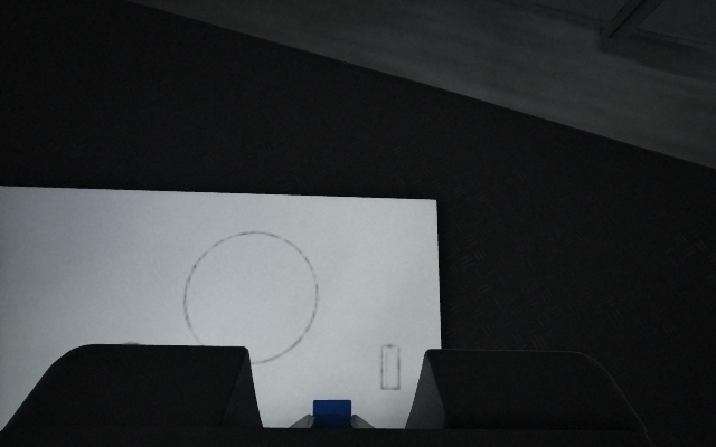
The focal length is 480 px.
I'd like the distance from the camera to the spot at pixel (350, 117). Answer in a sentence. The camera depth at the spot at pixel (350, 117) is 26.1 cm.
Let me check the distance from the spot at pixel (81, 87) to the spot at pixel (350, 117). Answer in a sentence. Going straight from the spot at pixel (81, 87) to the spot at pixel (350, 117) covers 14.6 cm.
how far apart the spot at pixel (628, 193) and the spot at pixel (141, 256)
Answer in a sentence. A string stretched from the spot at pixel (628, 193) to the spot at pixel (141, 256) would measure 24.9 cm.
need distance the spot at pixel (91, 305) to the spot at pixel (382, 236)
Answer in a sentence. From the spot at pixel (91, 305) to the spot at pixel (382, 236) it is 13.9 cm.
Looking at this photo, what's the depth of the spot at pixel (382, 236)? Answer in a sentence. The spot at pixel (382, 236) lies at roughly 23.7 cm from the camera.
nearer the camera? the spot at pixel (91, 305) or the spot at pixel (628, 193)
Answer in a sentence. Comparing how far the spot at pixel (91, 305) and the spot at pixel (628, 193) are from the camera, the nearer is the spot at pixel (91, 305).
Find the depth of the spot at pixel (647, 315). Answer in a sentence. The spot at pixel (647, 315) sits 23.7 cm from the camera.
